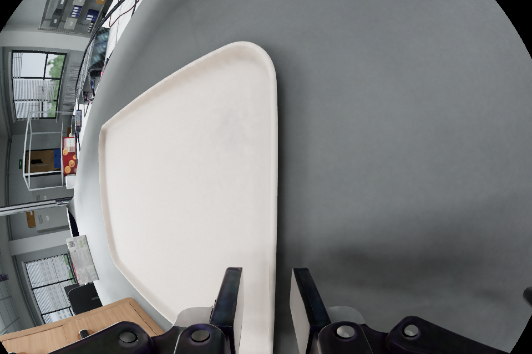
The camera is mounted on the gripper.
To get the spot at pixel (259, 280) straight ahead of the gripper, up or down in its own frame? It's down.
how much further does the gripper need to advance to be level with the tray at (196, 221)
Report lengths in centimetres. Still 7.4 centimetres.
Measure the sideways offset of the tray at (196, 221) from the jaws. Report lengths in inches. Looks like 2.1 inches left.
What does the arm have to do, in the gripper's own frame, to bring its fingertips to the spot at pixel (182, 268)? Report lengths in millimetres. Shift 78 millimetres left, 46 millimetres down and 90 millimetres forward.
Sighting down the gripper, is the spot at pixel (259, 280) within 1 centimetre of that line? no
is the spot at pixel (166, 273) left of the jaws yes
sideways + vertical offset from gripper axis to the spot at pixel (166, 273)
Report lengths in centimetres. You'd move 10.9 centimetres left and 6.8 centimetres down.
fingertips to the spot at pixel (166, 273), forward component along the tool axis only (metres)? Roughly 0.112 metres ahead of the tips.
